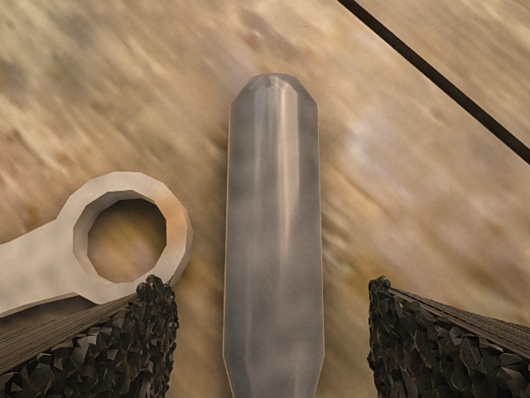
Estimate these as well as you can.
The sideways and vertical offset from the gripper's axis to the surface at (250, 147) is 5 mm left and 37 mm up.
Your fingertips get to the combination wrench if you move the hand 61 mm left, 4 mm up and 9 mm forward.
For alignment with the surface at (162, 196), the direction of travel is left.
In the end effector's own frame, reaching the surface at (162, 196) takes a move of 28 mm left, 22 mm up and 19 mm forward.
